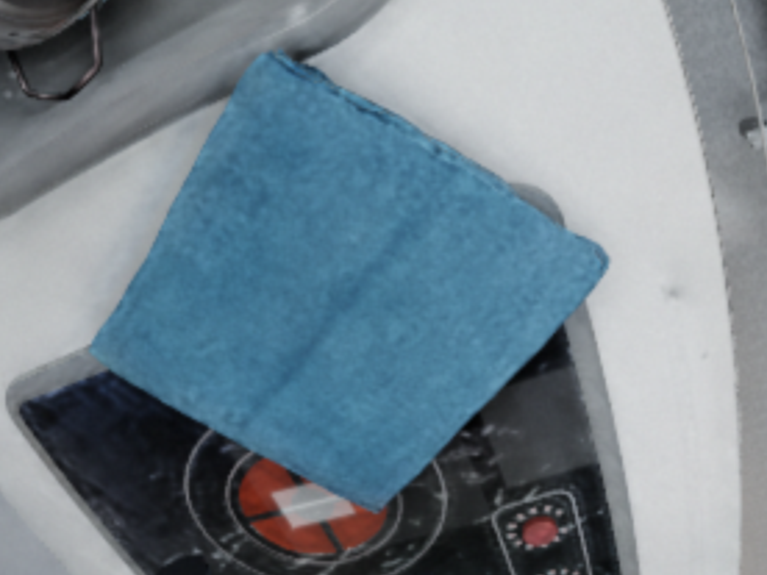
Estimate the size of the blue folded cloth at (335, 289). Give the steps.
Physical span ≈ 10.3 cm
Edge pixels: (175, 198), (505, 385)
Span in the image = √((505 - 175)² + (385 - 198)²) = 379 px
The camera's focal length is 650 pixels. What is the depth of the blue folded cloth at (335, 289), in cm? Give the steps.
Depth = focal length · physical span / span in the image = 650 · 10.3 / 379 = 17.7 cm
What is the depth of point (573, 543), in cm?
21.7
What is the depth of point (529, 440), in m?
0.196
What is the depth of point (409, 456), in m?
0.195
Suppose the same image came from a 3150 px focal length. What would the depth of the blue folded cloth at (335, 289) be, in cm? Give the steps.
Depth = focal length · physical span / span in the image = 3150 · 10.3 / 379 = 85.6 cm
